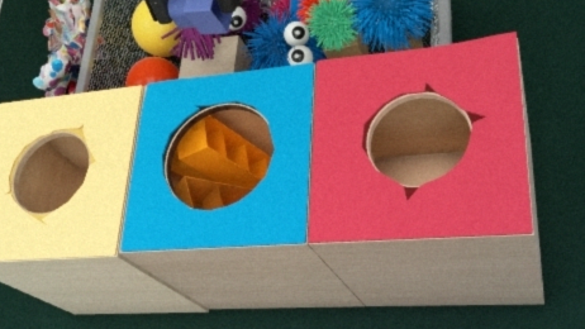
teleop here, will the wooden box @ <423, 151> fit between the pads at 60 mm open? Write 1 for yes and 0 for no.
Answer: 0
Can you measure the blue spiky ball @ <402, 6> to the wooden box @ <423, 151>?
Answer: 114 mm
